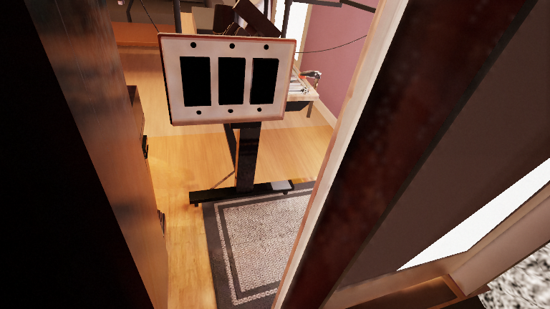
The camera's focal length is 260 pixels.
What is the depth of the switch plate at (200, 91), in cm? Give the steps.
Physical size ≈ 17.4 cm
Opposite edges: (164, 79), (289, 84)
Size in the image = √((289 - 164)² + (84 - 79)²) = 125 px
Depth = focal length · physical size / size in the image = 260 · 17.4 / 125 = 36.2 cm
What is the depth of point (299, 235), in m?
0.715
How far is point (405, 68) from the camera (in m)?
0.365
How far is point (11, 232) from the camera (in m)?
0.472
